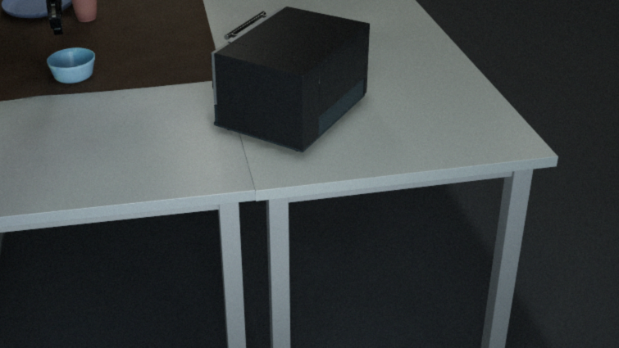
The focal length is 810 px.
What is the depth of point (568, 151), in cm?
298.0
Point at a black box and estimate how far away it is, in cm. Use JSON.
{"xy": [290, 57], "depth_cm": 165.0}
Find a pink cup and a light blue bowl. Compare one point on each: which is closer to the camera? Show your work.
Pink cup: pixel (84, 2), depth ≈ 234.0 cm
Light blue bowl: pixel (75, 61), depth ≈ 210.6 cm
Compare the depths: 210.6 < 234.0
Closer: light blue bowl
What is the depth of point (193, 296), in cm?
242.3
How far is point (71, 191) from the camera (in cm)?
161.6
